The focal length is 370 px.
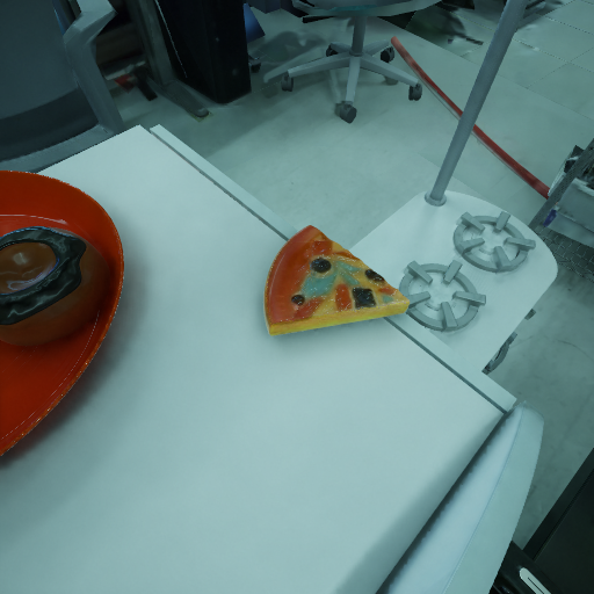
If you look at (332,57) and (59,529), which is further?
(332,57)

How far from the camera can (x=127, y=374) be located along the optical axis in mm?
174

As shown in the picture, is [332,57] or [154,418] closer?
[154,418]

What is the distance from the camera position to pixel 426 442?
159mm

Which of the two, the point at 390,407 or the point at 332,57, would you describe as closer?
the point at 390,407

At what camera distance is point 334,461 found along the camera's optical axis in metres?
0.15

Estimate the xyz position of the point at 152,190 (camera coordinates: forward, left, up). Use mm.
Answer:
(241, 93, 68)

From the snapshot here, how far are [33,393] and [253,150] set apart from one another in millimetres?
1541

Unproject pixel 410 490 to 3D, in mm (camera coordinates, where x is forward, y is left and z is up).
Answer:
(149, -45, -77)

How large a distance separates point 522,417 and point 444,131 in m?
1.76

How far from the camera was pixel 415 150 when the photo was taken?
156.5 cm

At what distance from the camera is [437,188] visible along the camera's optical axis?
2.414 feet

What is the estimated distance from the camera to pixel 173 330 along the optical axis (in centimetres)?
18.7

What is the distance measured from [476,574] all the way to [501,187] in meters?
1.62

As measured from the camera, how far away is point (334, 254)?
0.627 feet

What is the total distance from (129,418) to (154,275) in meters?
0.08

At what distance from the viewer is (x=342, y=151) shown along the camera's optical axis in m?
1.56
